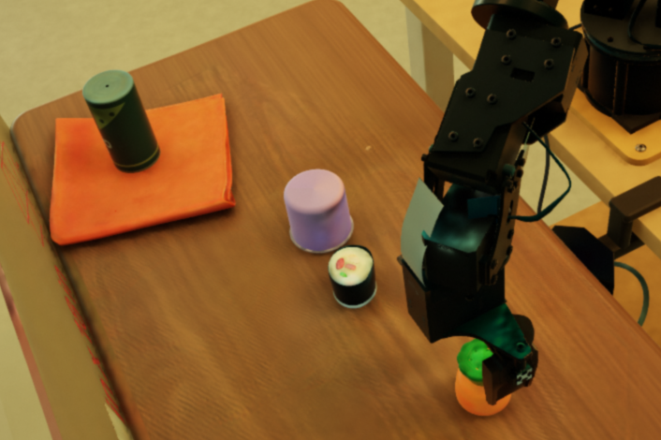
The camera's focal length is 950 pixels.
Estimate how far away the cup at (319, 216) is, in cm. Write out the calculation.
True size ~ 6.3 cm
Edges: (310, 170), (326, 252)
Apparent size = sqrt((326 - 310)**2 + (252 - 170)**2) = 84 px
Depth = focal length * true size / apparent size = 950 * 6.3 / 84 = 71.2 cm
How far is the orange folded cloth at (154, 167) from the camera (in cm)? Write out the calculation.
True size ~ 14.6 cm
Edges: (52, 183), (230, 156)
Apparent size = sqrt((230 - 52)**2 + (183 - 156)**2) = 180 px
Depth = focal length * true size / apparent size = 950 * 14.6 / 180 = 77.1 cm
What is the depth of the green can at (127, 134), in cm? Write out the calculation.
True size ~ 8.5 cm
Edges: (101, 72), (143, 170)
Apparent size = sqrt((143 - 101)**2 + (170 - 72)**2) = 107 px
Depth = focal length * true size / apparent size = 950 * 8.5 / 107 = 75.5 cm
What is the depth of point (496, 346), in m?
0.523
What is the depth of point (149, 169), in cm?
78.7
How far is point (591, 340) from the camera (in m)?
0.645
